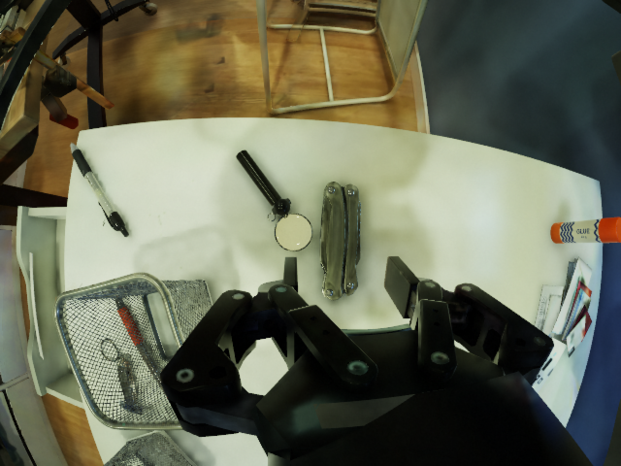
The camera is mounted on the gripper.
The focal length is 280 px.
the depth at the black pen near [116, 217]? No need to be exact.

That's 23cm.

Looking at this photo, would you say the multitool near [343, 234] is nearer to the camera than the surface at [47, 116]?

Yes

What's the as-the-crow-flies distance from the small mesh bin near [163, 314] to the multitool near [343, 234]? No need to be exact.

~18cm

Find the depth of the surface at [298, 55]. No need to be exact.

Depth: 101cm.

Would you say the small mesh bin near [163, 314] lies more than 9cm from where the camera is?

Yes

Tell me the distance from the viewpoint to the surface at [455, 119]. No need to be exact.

Its depth is about 75cm.

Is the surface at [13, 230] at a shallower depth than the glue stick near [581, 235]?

No

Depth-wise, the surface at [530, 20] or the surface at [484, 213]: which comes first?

The surface at [484, 213].

